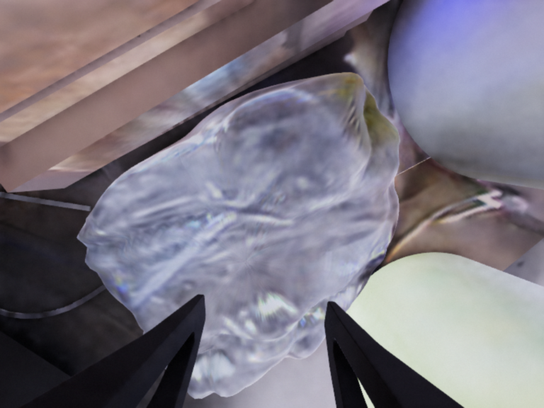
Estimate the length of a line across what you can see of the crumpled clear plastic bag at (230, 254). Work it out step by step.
Physical size ≈ 27.0 cm
Opposite edges: (136, 320), (399, 137)
Apparent size = √((399 - 136)² + (320 - 137)²) = 320 px
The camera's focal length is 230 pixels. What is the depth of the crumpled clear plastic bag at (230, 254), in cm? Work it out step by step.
Depth = focal length · physical size / apparent size = 230 · 27.0 / 320 = 19.4 cm
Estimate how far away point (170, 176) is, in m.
0.187
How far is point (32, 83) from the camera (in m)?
0.113
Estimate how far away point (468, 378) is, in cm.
13.8
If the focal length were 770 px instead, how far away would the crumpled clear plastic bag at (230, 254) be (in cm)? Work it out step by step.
Depth = focal length · physical size / apparent size = 770 · 27.0 / 320 = 65.0 cm
